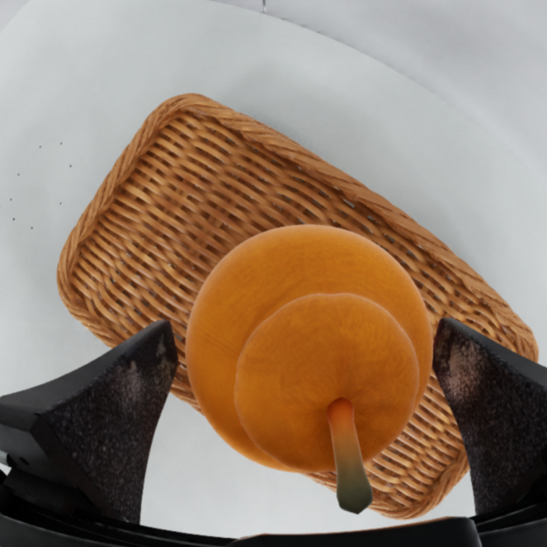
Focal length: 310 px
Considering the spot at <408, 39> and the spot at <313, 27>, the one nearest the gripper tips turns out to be the spot at <408, 39>.
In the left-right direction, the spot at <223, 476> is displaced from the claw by 6 centimetres left.
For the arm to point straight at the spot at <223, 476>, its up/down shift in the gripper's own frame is 17 centimetres down.
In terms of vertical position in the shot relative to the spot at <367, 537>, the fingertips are further up.
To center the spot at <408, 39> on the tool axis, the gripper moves 9 centimetres right and 17 centimetres up.
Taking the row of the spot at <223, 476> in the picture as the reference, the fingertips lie above it.
